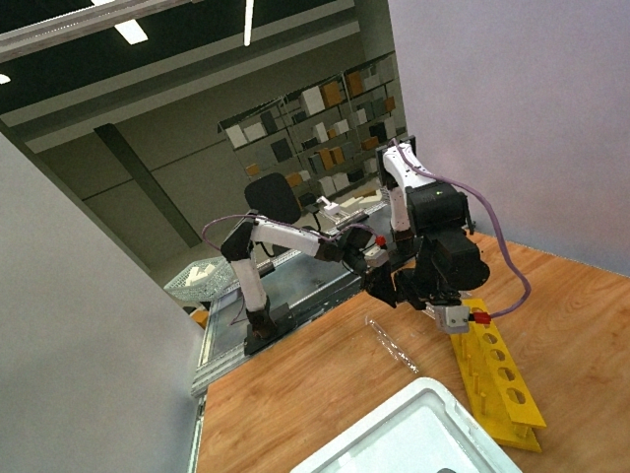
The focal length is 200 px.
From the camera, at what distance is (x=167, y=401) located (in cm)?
57.9

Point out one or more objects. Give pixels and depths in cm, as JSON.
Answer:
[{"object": "yellow test tube rack", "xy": [485, 369], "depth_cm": 41.8}, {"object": "large clear test tube", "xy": [386, 338], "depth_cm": 54.4}]

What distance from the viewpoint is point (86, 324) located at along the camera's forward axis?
1.590ft

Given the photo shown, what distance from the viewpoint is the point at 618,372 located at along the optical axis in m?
0.357

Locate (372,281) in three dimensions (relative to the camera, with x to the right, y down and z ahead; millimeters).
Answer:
(150, 116, 518)

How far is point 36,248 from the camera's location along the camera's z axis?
1.538ft

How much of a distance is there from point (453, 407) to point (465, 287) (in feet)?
0.565

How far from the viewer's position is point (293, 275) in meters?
0.991

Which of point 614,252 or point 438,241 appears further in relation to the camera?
point 614,252

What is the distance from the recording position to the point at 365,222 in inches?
45.73

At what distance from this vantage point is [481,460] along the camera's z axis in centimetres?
24.5

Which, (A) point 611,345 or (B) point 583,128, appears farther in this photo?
(B) point 583,128

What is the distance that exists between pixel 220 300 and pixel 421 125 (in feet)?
4.139

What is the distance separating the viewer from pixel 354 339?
0.595 metres

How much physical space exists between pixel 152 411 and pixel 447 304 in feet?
2.531

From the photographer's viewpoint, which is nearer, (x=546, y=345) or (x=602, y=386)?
(x=602, y=386)

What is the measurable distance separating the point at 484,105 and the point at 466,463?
0.836m

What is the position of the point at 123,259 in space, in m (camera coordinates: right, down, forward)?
(-0.661, 0.080, 0.687)
